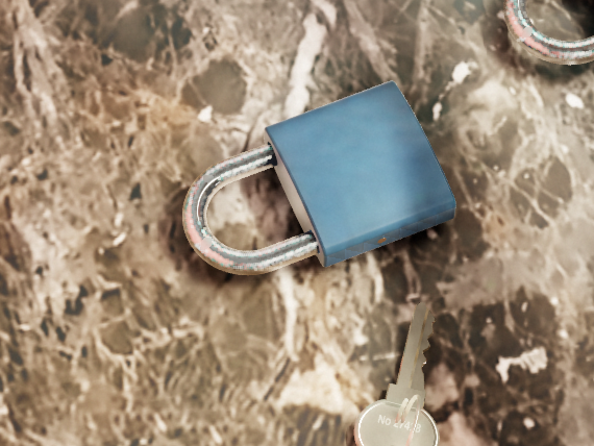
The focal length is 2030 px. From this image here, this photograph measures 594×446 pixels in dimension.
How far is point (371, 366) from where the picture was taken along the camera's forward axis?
0.474 meters

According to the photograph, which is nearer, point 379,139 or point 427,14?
point 379,139

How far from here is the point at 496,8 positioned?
1.707 ft

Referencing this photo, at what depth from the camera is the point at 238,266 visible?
475 mm

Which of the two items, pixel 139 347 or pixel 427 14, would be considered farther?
pixel 427 14

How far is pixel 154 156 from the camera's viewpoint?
0.500 meters

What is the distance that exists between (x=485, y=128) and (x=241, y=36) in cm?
6.6

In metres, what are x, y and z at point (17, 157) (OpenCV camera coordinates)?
(-0.069, -0.016, 0.500)

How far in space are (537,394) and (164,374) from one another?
8.7cm

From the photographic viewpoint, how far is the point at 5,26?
1.698 ft

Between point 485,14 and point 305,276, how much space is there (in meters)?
0.087

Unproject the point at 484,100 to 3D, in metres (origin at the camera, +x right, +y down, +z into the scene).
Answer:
(0.046, -0.030, 0.508)

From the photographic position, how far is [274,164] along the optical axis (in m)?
0.490

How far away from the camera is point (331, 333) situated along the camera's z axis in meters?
0.478

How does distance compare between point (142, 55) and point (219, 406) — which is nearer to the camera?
point (219, 406)

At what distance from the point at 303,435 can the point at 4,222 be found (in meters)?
0.091

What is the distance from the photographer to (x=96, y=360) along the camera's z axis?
18.69 inches
